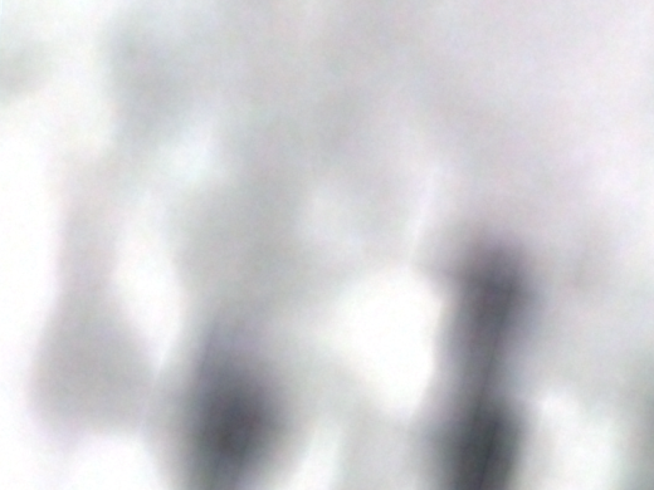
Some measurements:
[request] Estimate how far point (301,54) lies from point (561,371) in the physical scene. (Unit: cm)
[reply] Taking depth into account, point (561,371) and point (301,54) are 2cm apart.
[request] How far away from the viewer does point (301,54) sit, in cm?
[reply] From where the picture was taken, point (301,54) is about 6cm away.
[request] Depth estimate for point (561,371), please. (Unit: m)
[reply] Point (561,371) has a depth from the camera of 0.05m.
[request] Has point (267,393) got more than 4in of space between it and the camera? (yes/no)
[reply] No
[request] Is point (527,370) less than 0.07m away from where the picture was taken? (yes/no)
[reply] Yes
